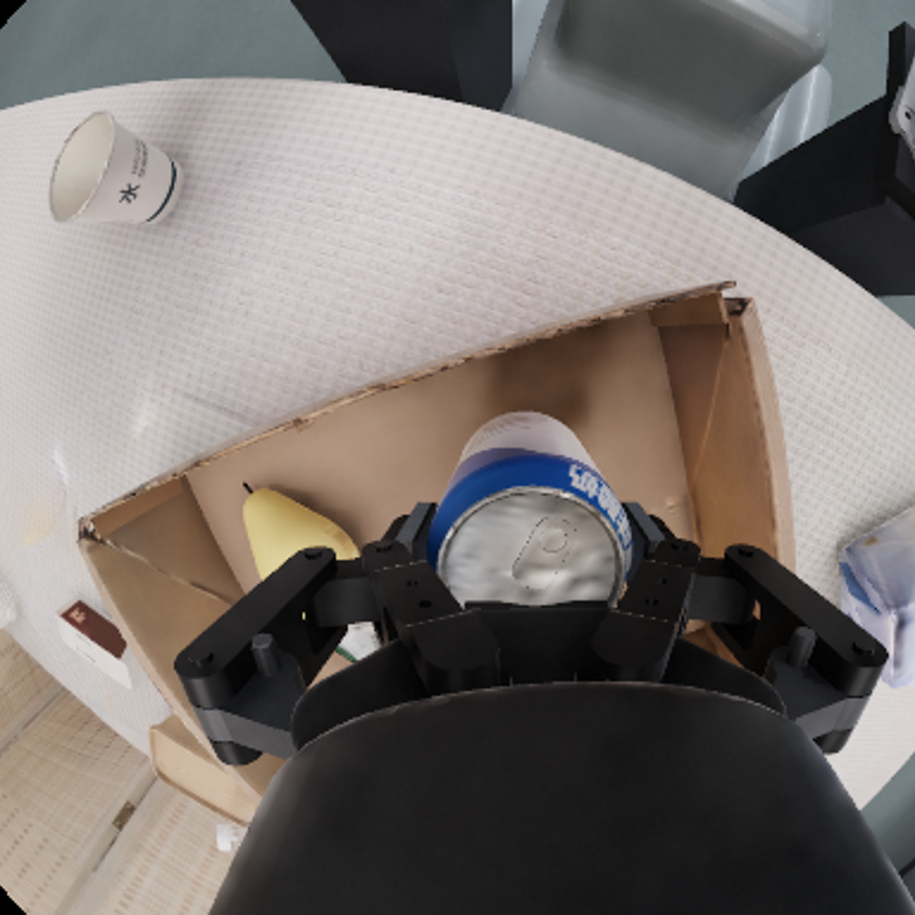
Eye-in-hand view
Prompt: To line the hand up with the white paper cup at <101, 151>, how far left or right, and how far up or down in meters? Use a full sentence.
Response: To center the white paper cup at <101, 151> on the tool axis, the gripper moves 0.288 metres left and 0.226 metres up.

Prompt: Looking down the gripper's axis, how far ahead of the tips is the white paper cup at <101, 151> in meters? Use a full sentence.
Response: For the fingertips to be even with the white paper cup at <101, 151>, the arm must advance 0.066 metres.

